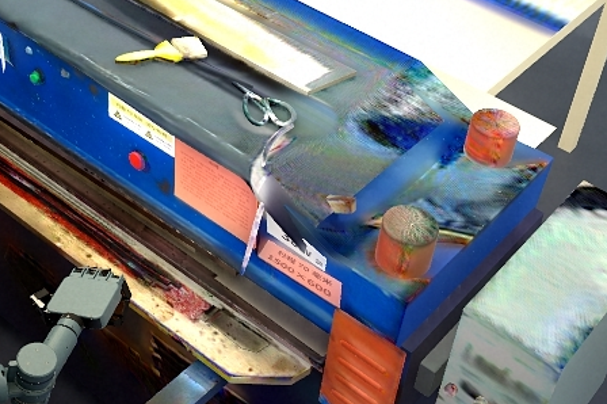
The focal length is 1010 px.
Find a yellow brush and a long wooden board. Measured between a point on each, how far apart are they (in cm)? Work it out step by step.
Yellow brush: pixel (175, 50), depth ≈ 194.0 cm
Long wooden board: pixel (237, 31), depth ≈ 200.4 cm
Gap in the image plane ≈ 12.6 cm
Depth gap = 200.4 − 194.0 = 6.4 cm
Total distance = √(gap in the image plane² + depth gap²) = √(12.6² + 6.4²) = 14.1 cm
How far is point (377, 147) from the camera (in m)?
1.816
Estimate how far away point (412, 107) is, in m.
1.913
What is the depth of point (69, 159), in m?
2.140
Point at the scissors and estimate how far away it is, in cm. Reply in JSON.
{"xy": [248, 92], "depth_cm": 185.5}
